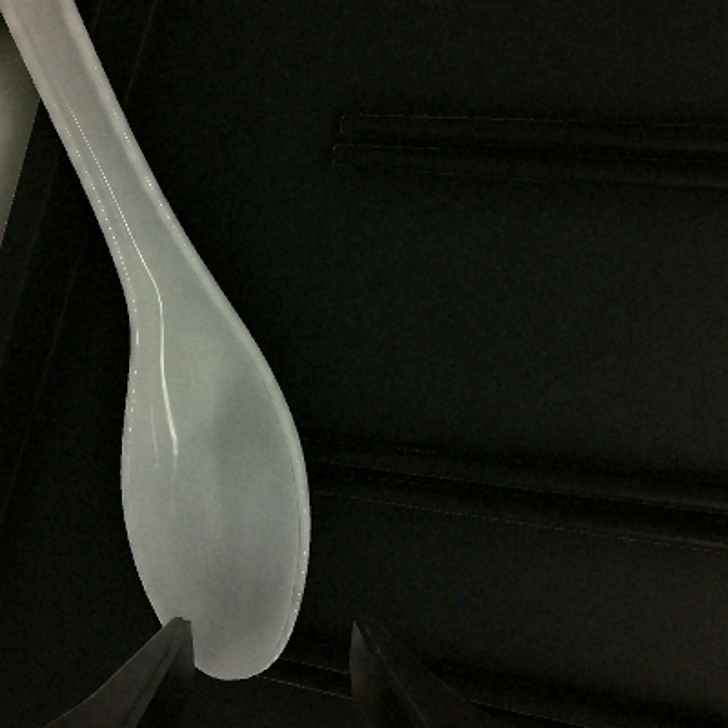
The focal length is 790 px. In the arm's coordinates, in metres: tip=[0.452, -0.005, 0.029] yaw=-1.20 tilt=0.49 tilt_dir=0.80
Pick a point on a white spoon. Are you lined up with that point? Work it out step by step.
White spoon: pixel (204, 432)
Spot straight below the gripper: (294, 578)
Gap right in the picture ≈ -0.023 m
Gap up in the picture ≈ 0.020 m
Picture right, in the arm's axes = (cos(yaw), sin(yaw)) = (cos(-1.20), sin(-1.20)) = (0.362, -0.932)
Picture up, in the arm's axes = (-sin(yaw), cos(yaw)) = (0.932, 0.362)
Move = gap right · picture right + gap up · picture up = -0.023 · (0.362, -0.932) + 0.020 · (0.932, 0.362) = (0.010, 0.029) m
Target = tip + move = (0.452, -0.005) + (0.010, 0.029) = (0.462, 0.024) m
Distance to move = √(0.010² + 0.029²) = 0.031 m
Lined up (within 0.02 m)? 0.031 ≥ 0.02, so no
